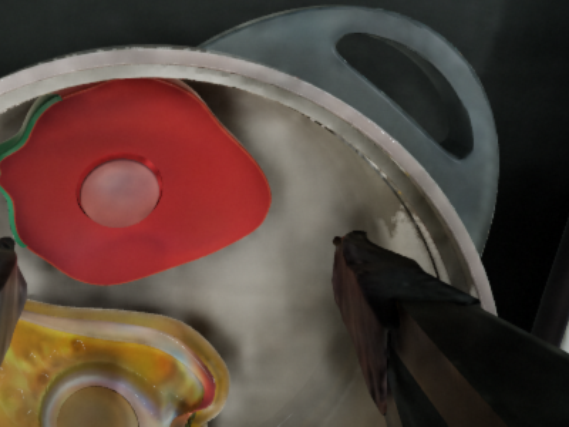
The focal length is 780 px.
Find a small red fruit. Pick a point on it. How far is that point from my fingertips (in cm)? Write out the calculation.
Where the fingertips would meet: pixel (180, 251), depth ≈ 15.3 cm
Small red fruit: pixel (133, 175), depth ≈ 14.9 cm
Ahead = object depth - fingertip depth = 14.9 - 15.3 = -0.4 cm
Right of the fingertips ≈ -0.9 cm
Down from the fingertips ≈ -1.5 cm
Straight-line distance = √(ahead² + right² + down²) = √((-0.4)² + (-0.9)² + (-1.5)²) = 1.8 cm
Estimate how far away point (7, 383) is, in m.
0.168
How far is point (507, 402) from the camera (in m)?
0.092
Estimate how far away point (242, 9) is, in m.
0.173
